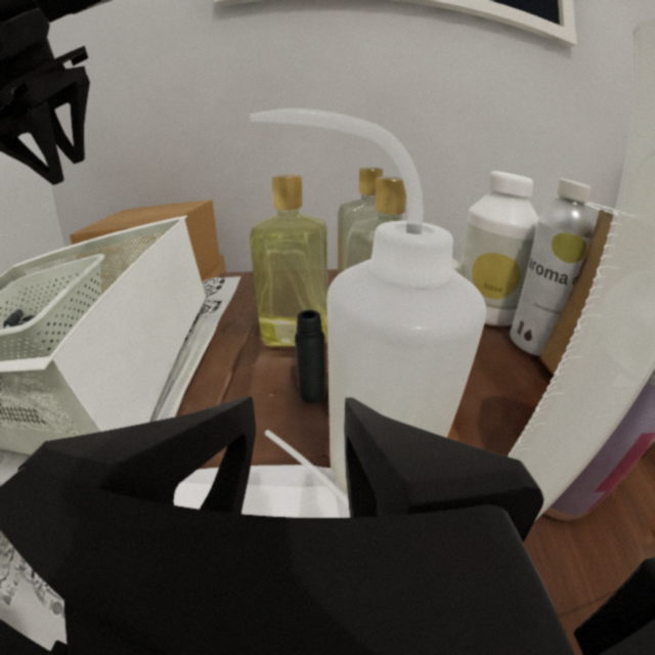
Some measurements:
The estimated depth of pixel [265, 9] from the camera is 61.7 cm.
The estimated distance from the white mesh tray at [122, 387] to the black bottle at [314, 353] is 15.1 cm.
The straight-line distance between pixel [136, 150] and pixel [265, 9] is 56.9 cm.
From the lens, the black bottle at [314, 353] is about 25.3 cm away.
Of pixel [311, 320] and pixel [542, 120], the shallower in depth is pixel [311, 320].
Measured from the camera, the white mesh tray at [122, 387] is 21.8 cm away.
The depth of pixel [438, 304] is 12.4 cm.
